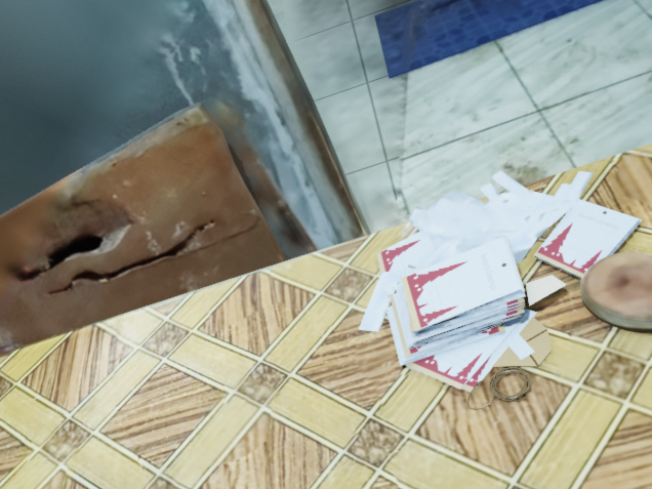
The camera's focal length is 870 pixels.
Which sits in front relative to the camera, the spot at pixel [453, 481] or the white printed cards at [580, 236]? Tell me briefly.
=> The spot at pixel [453, 481] is nearer the lens.
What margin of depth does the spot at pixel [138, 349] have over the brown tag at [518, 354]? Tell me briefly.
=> Looks like 15.7 cm.
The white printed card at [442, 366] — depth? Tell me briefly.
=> 70.0 cm from the camera.
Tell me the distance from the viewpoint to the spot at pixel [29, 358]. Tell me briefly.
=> About 88.7 cm.
